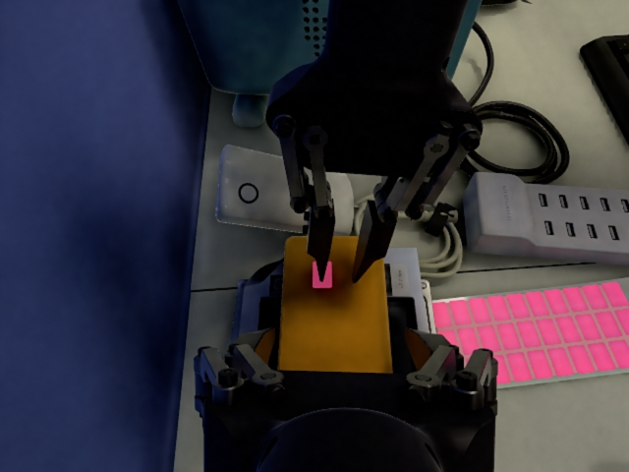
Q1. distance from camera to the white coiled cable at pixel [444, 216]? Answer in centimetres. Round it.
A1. 29

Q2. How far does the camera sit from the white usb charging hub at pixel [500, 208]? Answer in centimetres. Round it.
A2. 28

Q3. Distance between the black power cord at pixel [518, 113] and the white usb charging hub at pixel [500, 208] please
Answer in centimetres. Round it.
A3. 14

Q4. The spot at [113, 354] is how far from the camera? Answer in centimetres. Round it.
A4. 20

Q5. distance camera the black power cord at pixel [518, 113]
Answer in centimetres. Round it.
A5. 36

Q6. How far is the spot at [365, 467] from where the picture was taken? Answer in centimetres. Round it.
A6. 7

